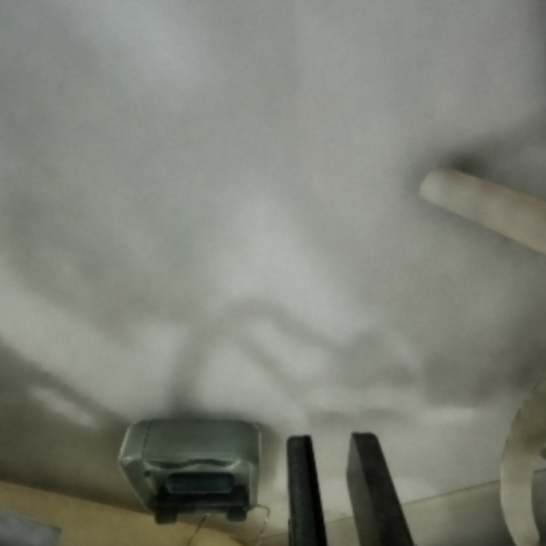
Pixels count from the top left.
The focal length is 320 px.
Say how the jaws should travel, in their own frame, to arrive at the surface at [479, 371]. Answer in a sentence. Move the gripper 4.1 cm to the right, 2.5 cm up and 0.7 cm forward.
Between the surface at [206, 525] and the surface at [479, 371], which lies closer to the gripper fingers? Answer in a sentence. Between the surface at [479, 371] and the surface at [206, 525], the end-of-arm tool is nearest to the surface at [479, 371].
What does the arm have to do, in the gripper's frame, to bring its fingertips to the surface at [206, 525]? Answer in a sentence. Move 5.3 cm to the left, 11.4 cm down and 4.4 cm forward.
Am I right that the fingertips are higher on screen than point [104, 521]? Yes.
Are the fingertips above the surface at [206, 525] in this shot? Yes.
